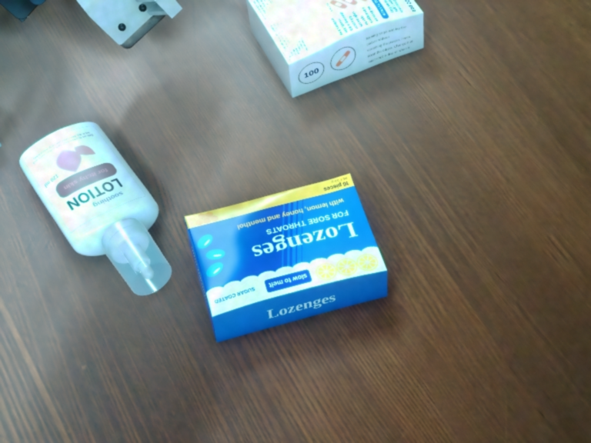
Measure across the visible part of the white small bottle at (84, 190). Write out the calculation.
Physical size: about 6.2 cm
Endpoints: (50, 213), (126, 163)
Size in pixels = sqrt((126 - 50)^2 + (213 - 163)^2) = 91 px
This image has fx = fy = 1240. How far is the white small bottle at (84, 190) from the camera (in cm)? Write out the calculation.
Distance from the camera = focal length * physical size / size in pixels = 1240 * 6.2 / 91 = 84.5 cm
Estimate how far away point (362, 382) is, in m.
0.754
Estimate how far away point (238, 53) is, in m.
0.923
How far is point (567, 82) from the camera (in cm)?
88.5
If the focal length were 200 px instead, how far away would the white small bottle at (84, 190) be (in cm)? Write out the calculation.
Distance from the camera = focal length * physical size / size in pixels = 200 * 6.2 / 91 = 13.6 cm
